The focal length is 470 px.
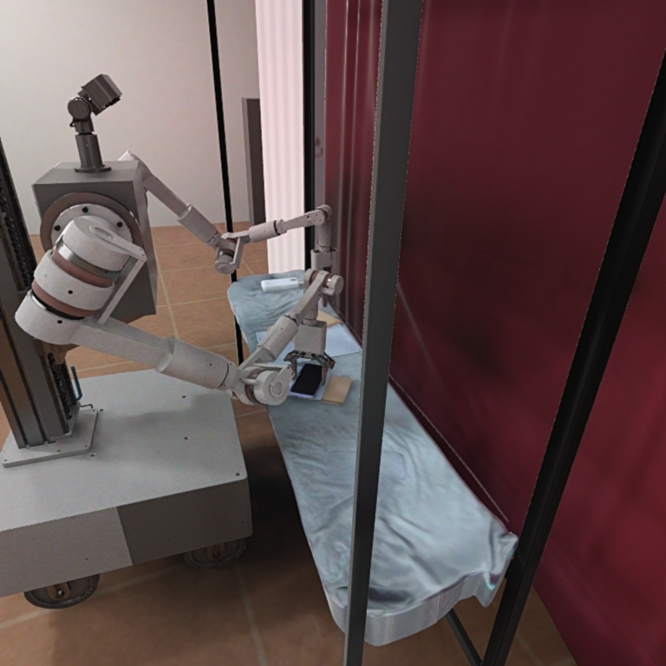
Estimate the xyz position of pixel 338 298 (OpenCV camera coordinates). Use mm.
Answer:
(28, -172, 2349)

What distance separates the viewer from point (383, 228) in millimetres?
431

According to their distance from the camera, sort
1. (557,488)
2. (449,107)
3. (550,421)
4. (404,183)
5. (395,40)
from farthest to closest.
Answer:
(449,107)
(550,421)
(557,488)
(404,183)
(395,40)

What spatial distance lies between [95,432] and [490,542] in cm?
97.9

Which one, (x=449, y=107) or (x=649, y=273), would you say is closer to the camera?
(x=649, y=273)

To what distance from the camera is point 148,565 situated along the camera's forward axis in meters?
1.32

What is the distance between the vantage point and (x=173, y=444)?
1.18 m

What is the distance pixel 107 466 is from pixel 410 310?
1.07 meters

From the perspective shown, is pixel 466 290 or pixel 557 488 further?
pixel 466 290

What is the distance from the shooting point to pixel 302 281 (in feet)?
6.63

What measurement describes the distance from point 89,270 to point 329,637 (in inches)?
40.95

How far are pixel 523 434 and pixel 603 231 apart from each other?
0.61 m

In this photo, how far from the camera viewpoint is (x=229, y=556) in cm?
129.1

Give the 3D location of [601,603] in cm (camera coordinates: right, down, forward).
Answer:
(59.3, 59.6, 103.1)

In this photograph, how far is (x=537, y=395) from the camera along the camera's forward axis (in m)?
1.22

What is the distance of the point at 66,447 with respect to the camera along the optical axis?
1138 millimetres

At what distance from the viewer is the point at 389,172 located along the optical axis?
1.339 ft

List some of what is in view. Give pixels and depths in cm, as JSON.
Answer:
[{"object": "tan envelope", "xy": [335, 387], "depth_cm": 132.0}, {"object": "black smartphone", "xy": [303, 383], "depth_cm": 130.8}]
